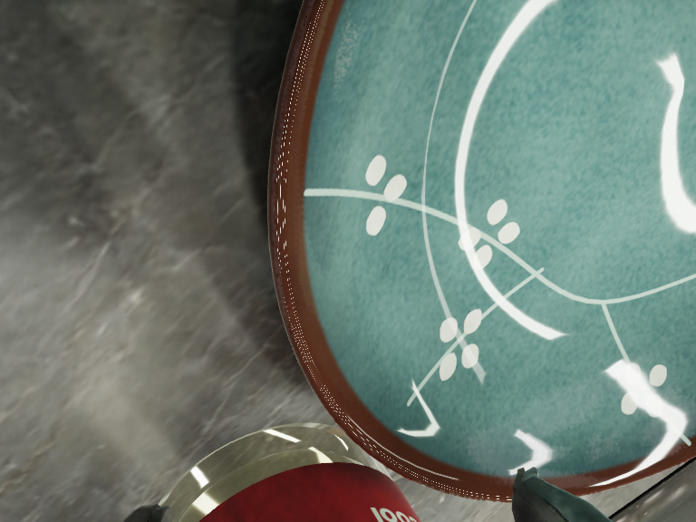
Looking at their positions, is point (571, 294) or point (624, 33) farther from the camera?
point (571, 294)

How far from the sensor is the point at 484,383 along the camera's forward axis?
0.225 meters

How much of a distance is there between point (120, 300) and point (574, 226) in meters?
0.103

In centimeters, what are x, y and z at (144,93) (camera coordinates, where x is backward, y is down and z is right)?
(-16.7, -2.9, -3.5)

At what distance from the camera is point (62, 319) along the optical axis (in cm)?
18.4

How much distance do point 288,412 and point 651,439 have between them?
0.100 meters

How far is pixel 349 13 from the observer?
0.149 metres

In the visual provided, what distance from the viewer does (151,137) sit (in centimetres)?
17.2

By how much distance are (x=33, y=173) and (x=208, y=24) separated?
39 mm

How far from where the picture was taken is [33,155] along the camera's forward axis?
16.5 cm

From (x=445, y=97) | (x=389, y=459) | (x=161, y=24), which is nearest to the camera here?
(x=161, y=24)

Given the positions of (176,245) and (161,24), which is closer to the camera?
(161,24)

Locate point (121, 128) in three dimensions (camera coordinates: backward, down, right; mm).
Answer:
(-169, -23, -40)

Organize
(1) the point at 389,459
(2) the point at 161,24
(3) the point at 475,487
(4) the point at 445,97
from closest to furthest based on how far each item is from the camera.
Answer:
(2) the point at 161,24, (4) the point at 445,97, (1) the point at 389,459, (3) the point at 475,487

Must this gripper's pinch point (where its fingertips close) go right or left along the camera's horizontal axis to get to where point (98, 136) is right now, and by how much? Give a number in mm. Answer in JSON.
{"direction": "left", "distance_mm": 42}

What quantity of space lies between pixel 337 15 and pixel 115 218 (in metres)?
0.060

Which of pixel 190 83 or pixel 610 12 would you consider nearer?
pixel 190 83

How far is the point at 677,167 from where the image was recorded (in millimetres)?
225

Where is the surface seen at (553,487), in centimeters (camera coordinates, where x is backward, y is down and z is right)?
(-12.7, 3.0, 2.7)

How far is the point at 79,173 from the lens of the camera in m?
0.170

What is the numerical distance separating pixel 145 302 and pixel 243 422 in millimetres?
44

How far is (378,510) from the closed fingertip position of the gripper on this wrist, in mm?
67

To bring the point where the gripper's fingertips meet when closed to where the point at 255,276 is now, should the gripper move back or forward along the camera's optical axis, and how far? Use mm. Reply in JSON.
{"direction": "forward", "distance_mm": 59}

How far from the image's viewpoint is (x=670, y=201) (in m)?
0.231

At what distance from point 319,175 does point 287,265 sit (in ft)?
0.054

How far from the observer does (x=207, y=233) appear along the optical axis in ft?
0.616

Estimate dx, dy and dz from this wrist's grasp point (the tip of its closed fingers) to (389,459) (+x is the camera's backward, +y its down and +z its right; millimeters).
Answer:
(-65, 11, 10)
